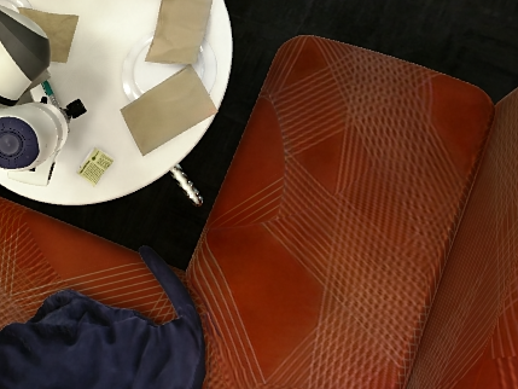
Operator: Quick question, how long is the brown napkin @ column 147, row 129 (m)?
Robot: Around 0.166 m.
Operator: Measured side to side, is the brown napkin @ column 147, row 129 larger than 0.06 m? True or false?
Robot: True.
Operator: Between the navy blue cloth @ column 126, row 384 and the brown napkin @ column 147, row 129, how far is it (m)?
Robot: Around 0.559 m.
